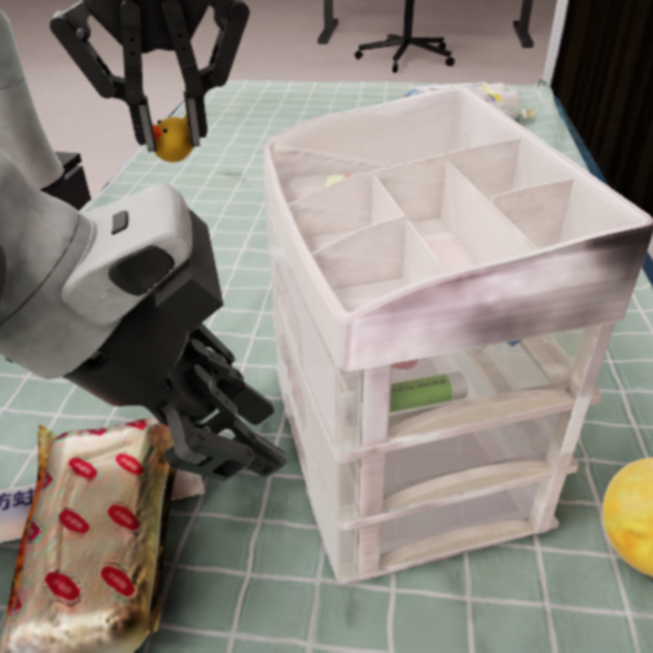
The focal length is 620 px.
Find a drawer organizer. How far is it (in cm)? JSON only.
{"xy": [460, 252], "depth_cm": 37.4}
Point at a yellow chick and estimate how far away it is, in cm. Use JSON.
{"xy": [171, 141], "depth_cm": 46.5}
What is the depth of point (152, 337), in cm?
35.7
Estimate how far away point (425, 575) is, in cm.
40.3
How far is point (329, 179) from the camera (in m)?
0.442
